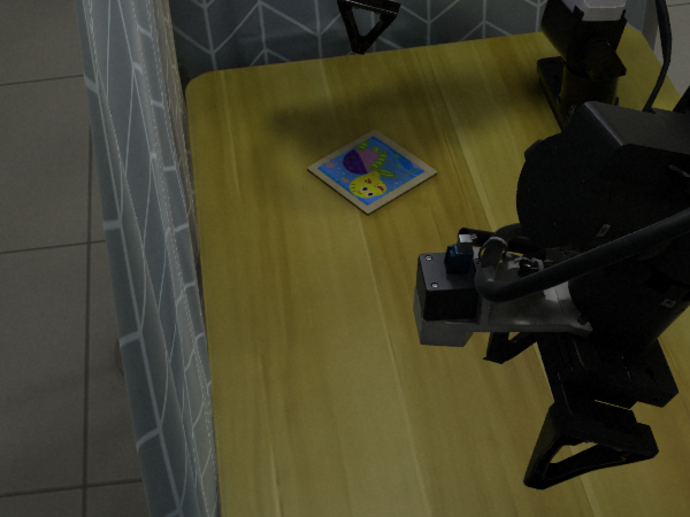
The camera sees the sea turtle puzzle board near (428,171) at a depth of 5 feet.
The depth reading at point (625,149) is 2 feet.
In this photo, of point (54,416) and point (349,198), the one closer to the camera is point (349,198).
